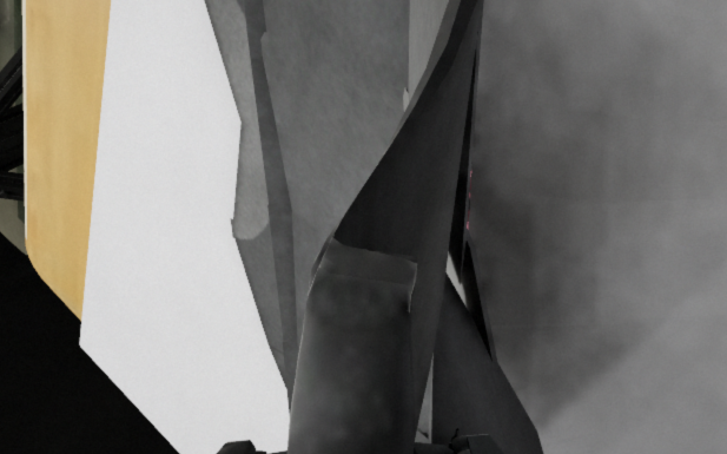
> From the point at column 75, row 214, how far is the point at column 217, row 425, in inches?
Around 7 inches.
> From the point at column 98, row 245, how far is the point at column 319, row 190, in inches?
Around 12 inches.
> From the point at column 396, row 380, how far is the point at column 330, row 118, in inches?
Around 8 inches.
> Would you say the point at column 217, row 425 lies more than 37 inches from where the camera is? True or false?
false
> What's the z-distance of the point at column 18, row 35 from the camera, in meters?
Somewhere near 1.84 meters.
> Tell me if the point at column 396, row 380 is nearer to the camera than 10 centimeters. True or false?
true
